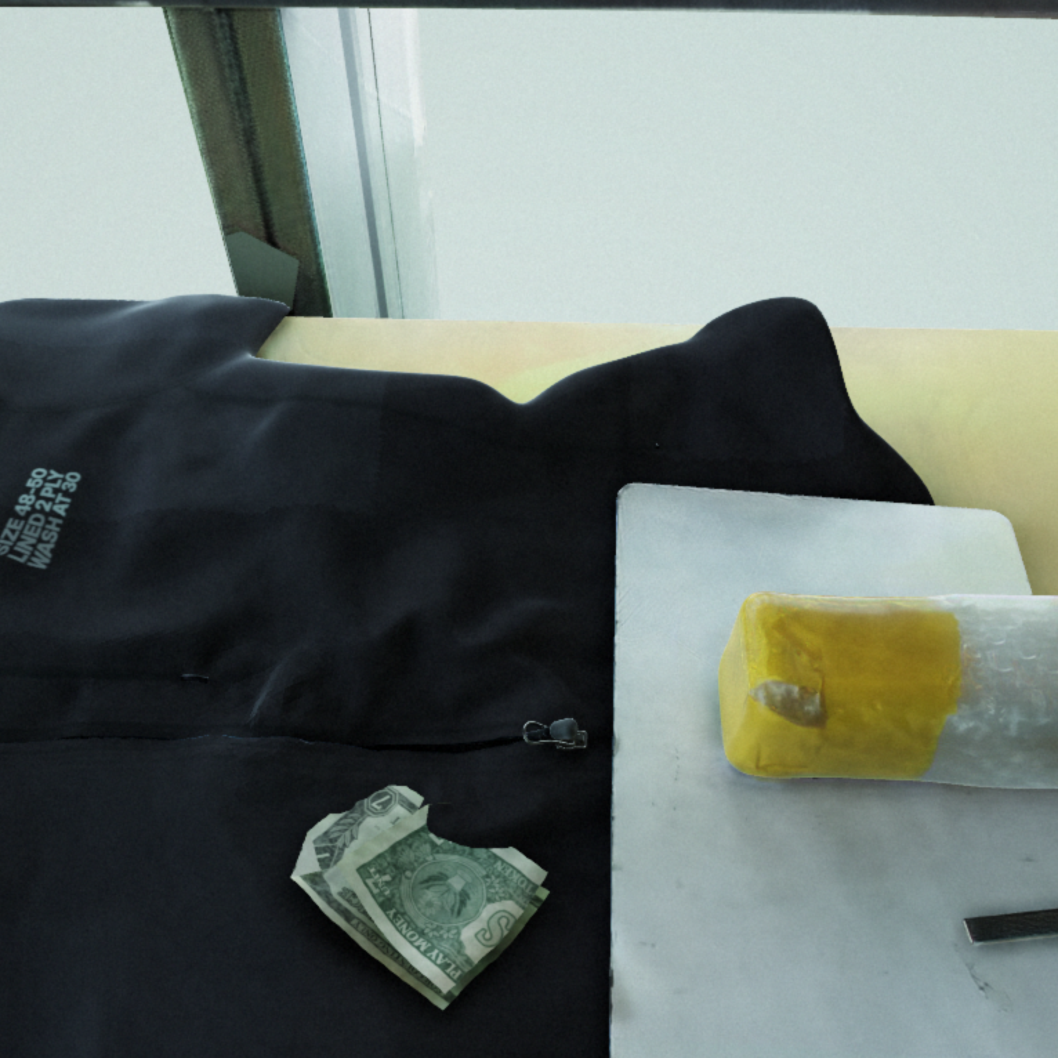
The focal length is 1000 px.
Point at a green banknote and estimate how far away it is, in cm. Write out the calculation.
Location: (406, 899)
Opposite edges: (330, 813), (504, 948)
Apparent size = √((504 - 330)² + (948 - 813)²) = 220 px
Real size ≈ 8.9 cm
Depth = focal length × real size / apparent size = 1000 × 8.9 / 220 = 40.5 cm
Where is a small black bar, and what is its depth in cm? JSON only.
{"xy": [1043, 927], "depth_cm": 37.7}
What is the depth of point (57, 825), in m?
0.41
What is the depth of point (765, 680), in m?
0.38
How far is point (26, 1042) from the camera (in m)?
0.35
